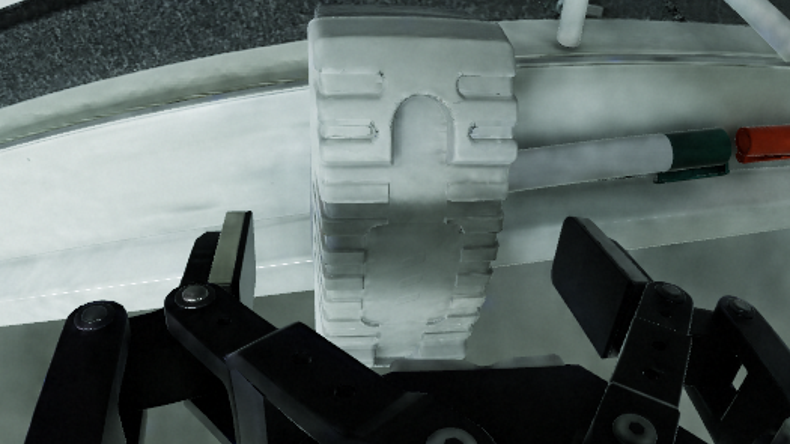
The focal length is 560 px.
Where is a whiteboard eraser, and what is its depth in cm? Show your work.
Location: (398, 292)
Endpoints: (310, 186), (508, 183)
Size in the image = sqrt((508 - 310)^2 + (186 - 183)^2) = 198 px
Actual size ≈ 5.8 cm
Depth = focal length * actual size / size in the image = 560 * 5.8 / 198 = 16.4 cm
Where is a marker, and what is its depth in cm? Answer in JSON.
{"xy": [605, 157], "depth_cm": 21.0}
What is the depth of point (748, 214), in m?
0.23
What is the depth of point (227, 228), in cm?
12.9
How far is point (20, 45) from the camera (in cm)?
80.9
